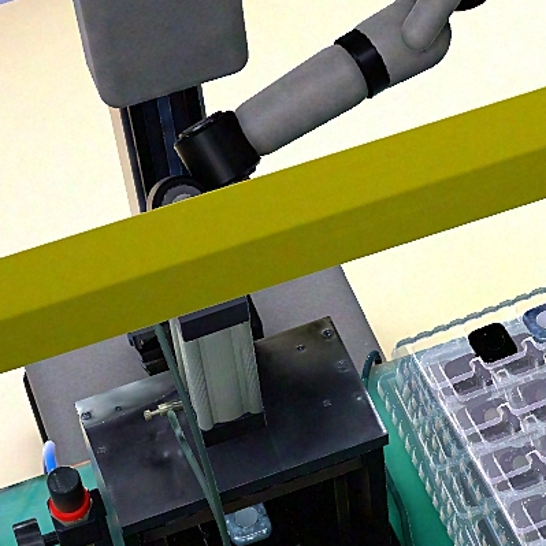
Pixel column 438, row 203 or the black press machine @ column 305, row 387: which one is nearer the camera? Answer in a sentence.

Between pixel column 438, row 203 and the black press machine @ column 305, row 387, the one that comes first in depth is pixel column 438, row 203.

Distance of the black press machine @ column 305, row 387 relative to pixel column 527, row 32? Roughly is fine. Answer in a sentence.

Measured point to point, pixel column 527, row 32 and the black press machine @ column 305, row 387 are 186 centimeters apart.

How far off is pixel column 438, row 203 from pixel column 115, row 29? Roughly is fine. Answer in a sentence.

Pixel column 115, row 29 and pixel column 438, row 203 are 141 centimeters apart.

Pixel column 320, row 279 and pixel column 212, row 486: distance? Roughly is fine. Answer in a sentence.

The Euclidean distance from pixel column 320, row 279 to pixel column 212, row 486 measures 130 centimeters.

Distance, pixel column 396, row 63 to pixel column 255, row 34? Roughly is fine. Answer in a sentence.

The estimated distance from pixel column 255, row 34 to pixel column 396, row 63 is 164 centimeters.

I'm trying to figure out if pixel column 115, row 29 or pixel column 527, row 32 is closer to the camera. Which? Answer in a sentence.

Of pixel column 115, row 29 and pixel column 527, row 32, nearest the camera position is pixel column 115, row 29.

